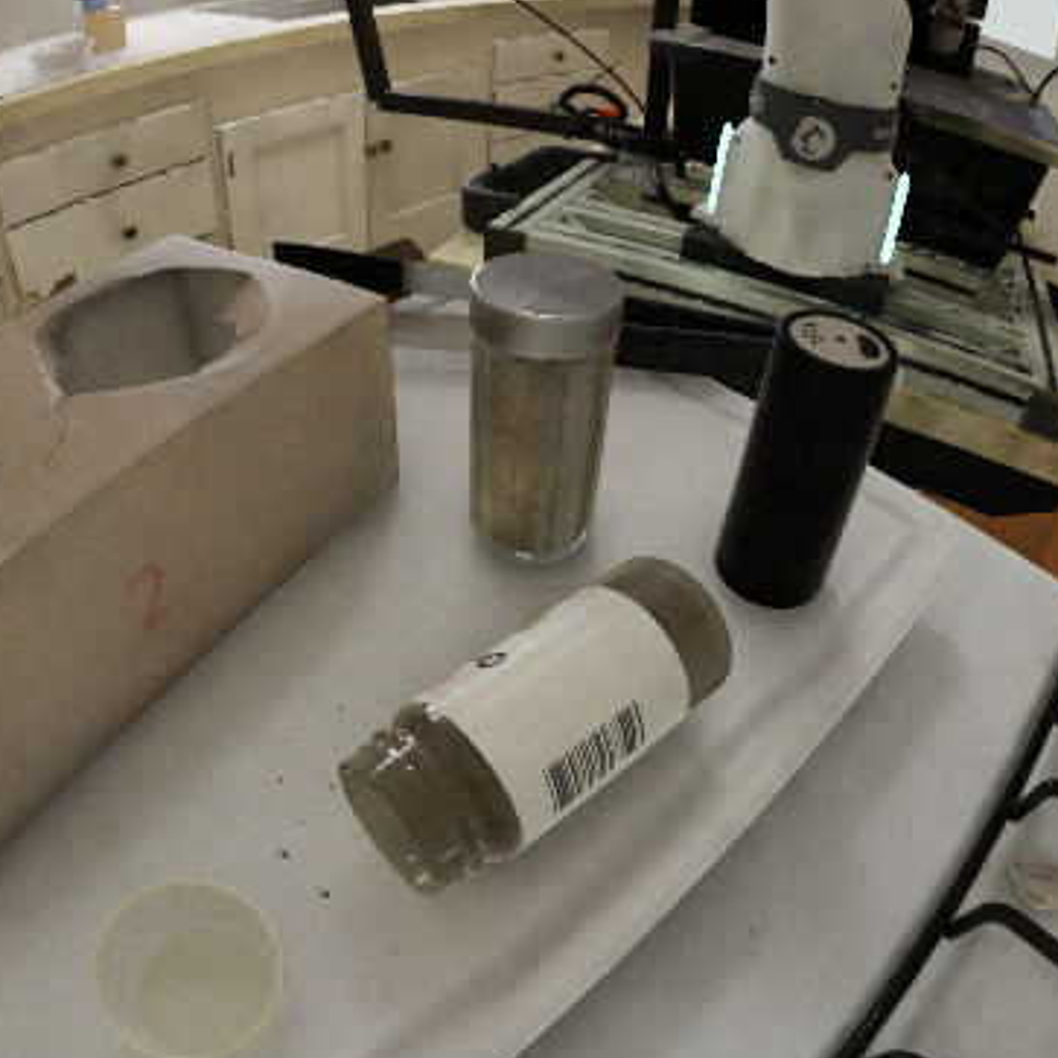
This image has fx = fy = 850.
Query: How broad is the spice jar at (604, 654)?
Result: approximately 4.3 centimetres
Query: I need the length of the spice jar at (604, 654).
Result: approximately 10.6 centimetres
Query: How far is it from the spice jar at (604, 654) over to the black cylinder jar at (823, 348)?
Result: approximately 10.5 centimetres
